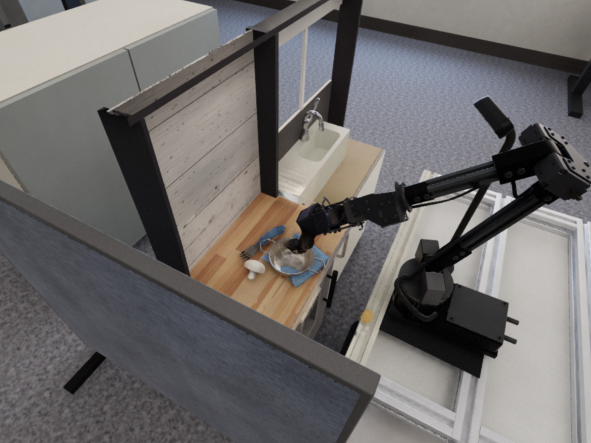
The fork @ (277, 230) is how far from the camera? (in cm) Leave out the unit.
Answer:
83.5
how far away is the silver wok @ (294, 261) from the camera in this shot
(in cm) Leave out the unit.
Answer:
78.7
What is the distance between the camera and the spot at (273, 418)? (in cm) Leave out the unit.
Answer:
60.8
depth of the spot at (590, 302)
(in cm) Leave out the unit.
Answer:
76.3
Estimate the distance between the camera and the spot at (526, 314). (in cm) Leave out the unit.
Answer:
77.2
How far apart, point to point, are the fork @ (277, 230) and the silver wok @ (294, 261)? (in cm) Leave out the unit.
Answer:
9.1
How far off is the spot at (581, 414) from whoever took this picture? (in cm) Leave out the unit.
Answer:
61.0
